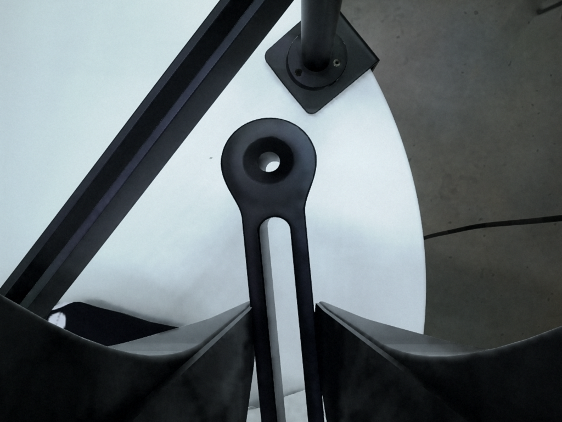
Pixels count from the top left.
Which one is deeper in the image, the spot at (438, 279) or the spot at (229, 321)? the spot at (438, 279)
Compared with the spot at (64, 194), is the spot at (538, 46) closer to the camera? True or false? false
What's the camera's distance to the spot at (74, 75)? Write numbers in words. three hundred forty-six millimetres
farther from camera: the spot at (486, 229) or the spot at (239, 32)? the spot at (486, 229)
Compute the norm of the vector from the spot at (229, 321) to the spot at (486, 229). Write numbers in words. one thousand one hundred seventeen millimetres
